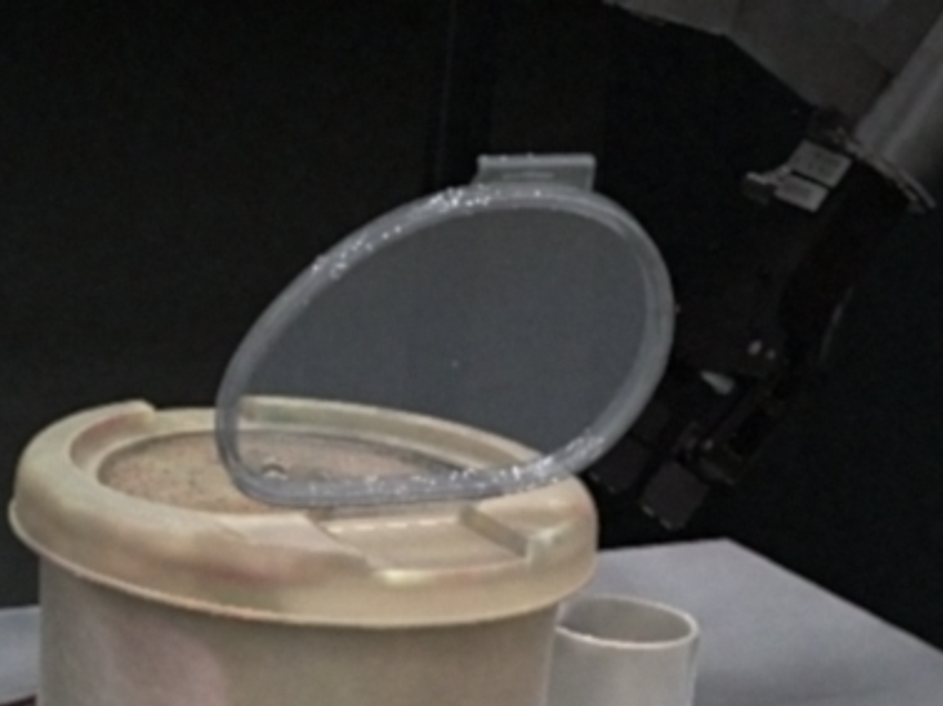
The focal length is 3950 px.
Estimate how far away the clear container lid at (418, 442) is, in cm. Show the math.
Physical span ≈ 19.4 cm
Edge pixels: (166, 603), (668, 284)
Span in the image = √((668 - 166)² + (603 - 284)²) = 595 px
Distance = focal length × physical span / span in the image = 3950 × 19.4 / 595 = 128.8 cm
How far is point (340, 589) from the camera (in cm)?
127.8
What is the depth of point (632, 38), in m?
3.390
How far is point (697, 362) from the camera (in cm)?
147.7
